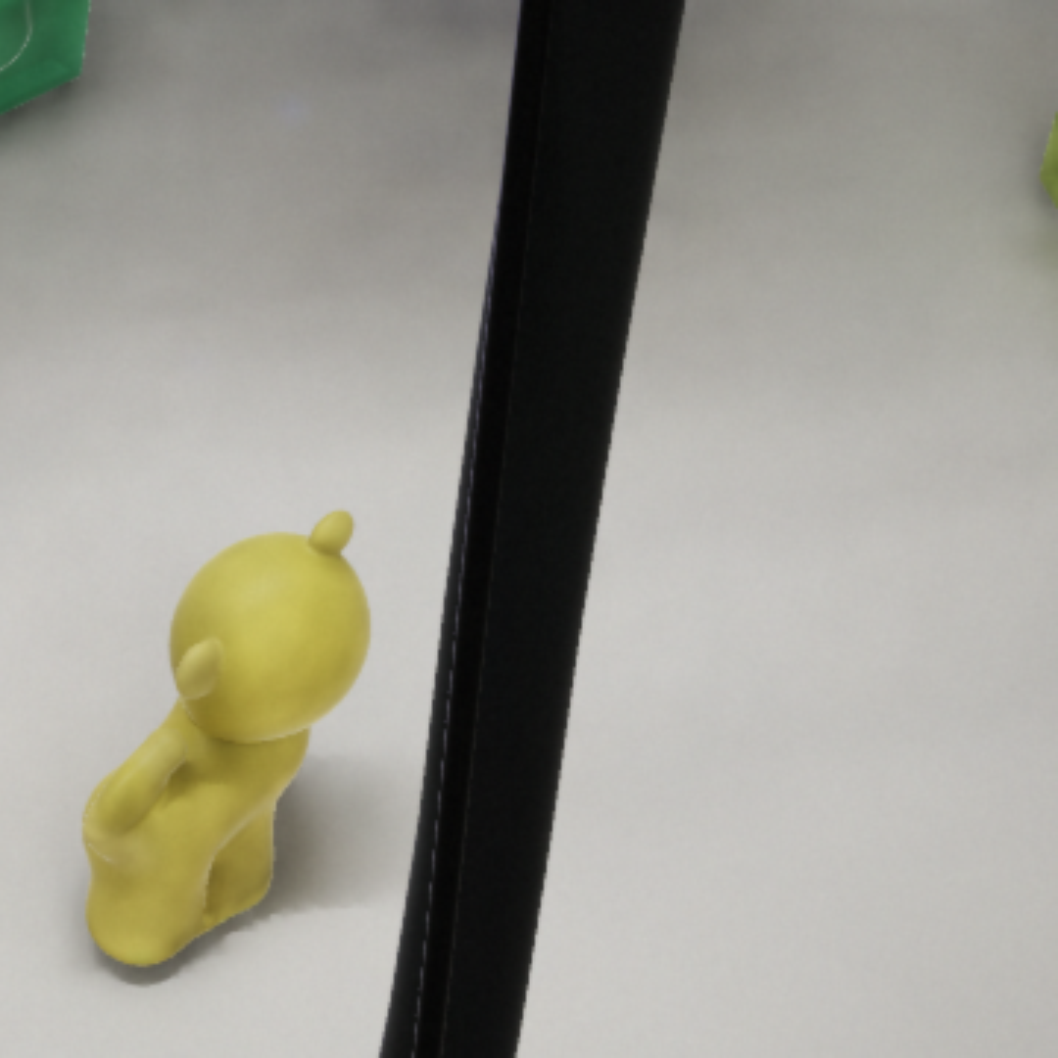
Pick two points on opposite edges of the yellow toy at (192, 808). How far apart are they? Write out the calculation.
Physical size: about 9.9 cm
Opposite edges: (127, 963), (315, 523)
Size in the image = sqrt((315 - 127)^2 + (963 - 523)^2) = 478 px
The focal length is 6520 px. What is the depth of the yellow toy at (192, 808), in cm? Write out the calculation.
Depth = focal length * physical size / size in the image = 6520 * 9.9 / 478 = 135.0 cm
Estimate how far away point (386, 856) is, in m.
1.382
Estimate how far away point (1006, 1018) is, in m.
1.367
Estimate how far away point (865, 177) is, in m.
1.540
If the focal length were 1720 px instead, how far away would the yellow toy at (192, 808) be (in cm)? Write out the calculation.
Depth = focal length * physical size / size in the image = 1720 * 9.9 / 478 = 35.6 cm
